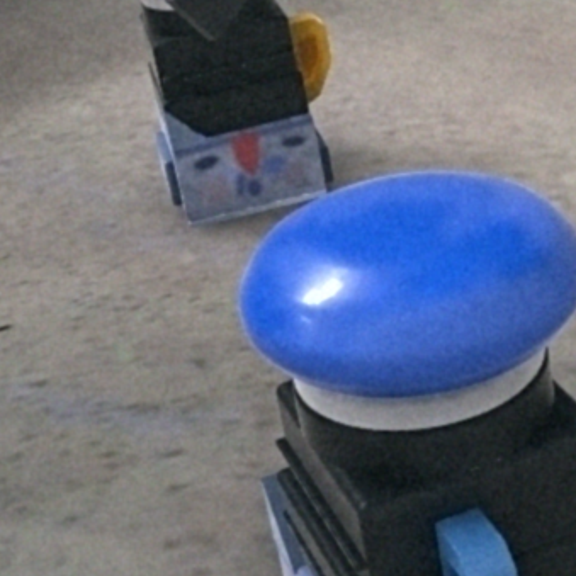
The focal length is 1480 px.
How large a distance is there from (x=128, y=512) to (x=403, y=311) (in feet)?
0.356

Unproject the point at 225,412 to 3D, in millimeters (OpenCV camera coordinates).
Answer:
(-12, 23, 273)

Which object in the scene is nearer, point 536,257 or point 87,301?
point 536,257

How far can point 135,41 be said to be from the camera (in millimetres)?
485

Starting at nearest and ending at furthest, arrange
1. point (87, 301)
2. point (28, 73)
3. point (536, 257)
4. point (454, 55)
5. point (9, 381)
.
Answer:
point (536, 257), point (9, 381), point (87, 301), point (454, 55), point (28, 73)

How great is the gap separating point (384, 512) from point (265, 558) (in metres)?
0.070

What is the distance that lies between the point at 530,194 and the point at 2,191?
240 mm

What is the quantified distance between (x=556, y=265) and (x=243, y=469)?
10.7 cm

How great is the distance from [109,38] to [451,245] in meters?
0.351

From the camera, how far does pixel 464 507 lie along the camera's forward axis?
0.558 feet

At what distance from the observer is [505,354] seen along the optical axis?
0.157 meters

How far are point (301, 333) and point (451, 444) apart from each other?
0.022 m

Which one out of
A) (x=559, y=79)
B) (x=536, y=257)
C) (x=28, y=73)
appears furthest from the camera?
(x=28, y=73)

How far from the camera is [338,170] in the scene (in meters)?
0.361

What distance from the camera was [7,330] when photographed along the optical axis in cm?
31.7

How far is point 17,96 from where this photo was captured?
457 millimetres

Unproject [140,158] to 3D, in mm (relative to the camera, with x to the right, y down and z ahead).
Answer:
(-39, -34, 392)

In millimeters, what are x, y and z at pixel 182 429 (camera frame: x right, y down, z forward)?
(-19, 26, 270)

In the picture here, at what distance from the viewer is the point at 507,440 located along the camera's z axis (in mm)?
169

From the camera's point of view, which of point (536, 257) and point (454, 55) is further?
point (454, 55)

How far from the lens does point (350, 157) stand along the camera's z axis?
1.205ft

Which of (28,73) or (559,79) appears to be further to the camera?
(28,73)

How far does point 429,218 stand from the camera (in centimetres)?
16.6
